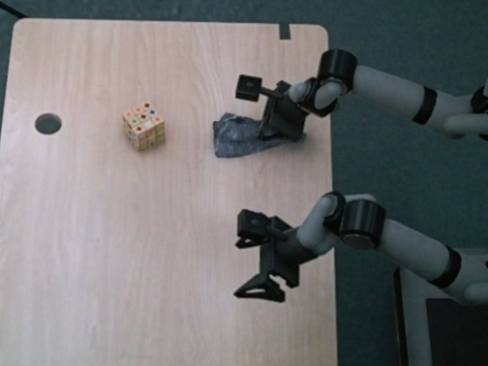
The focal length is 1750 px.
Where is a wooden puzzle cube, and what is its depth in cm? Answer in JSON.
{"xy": [139, 122], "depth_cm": 312.8}
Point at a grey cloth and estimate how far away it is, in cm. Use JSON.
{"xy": [238, 136], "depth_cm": 313.5}
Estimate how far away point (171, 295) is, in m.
2.971
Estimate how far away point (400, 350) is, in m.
3.557
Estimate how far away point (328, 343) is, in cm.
290.6
